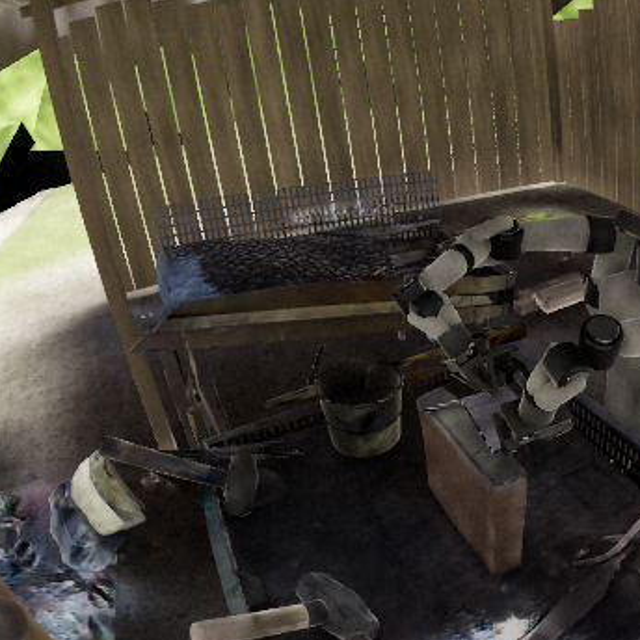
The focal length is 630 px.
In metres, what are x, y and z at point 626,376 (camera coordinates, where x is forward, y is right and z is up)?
(1.290, 0.688, -0.122)

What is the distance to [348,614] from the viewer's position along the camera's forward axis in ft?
3.256

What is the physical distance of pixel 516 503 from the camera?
1.010 m

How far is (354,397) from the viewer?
4.966ft

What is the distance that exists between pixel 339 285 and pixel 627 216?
0.702 meters

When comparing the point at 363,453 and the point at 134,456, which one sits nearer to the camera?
the point at 134,456

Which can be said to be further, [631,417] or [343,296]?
[343,296]

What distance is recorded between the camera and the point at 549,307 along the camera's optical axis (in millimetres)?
2806

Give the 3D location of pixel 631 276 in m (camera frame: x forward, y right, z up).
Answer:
(1.237, 0.670, 0.101)

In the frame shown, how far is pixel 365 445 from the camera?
1414 mm

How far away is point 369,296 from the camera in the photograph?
1569 millimetres

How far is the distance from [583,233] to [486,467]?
58.3 centimetres

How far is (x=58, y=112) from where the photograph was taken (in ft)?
6.040

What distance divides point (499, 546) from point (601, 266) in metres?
0.666

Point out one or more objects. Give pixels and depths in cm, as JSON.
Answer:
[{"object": "metal bucket", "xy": [365, 395], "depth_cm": 151.3}, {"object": "large rectangular block", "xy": [488, 501], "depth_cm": 102.4}]

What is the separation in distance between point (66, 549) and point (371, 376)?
115.7 cm

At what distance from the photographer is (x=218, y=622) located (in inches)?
35.40
